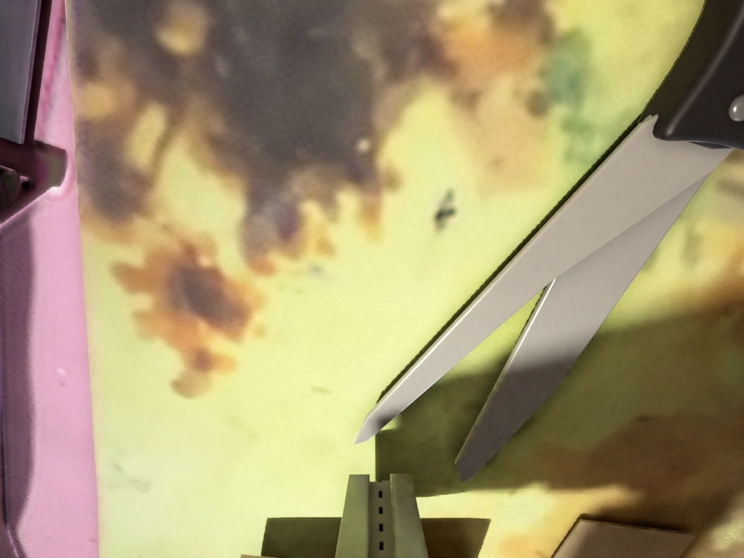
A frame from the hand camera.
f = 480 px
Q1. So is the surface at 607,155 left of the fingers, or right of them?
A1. right

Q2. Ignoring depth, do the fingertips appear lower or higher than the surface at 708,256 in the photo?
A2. lower

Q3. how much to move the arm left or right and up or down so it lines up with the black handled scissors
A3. 4.7 centimetres to the right, 8.3 centimetres up

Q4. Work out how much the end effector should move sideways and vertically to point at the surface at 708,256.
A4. 6.8 centimetres to the right, 6.1 centimetres up

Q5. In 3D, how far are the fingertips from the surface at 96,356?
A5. ~7.6 centimetres

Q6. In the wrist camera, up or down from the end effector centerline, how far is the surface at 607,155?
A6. 8.2 centimetres up

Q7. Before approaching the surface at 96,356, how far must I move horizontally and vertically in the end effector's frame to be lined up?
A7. 6.6 centimetres to the left, 3.6 centimetres up

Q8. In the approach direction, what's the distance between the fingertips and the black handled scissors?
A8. ~0.6 centimetres

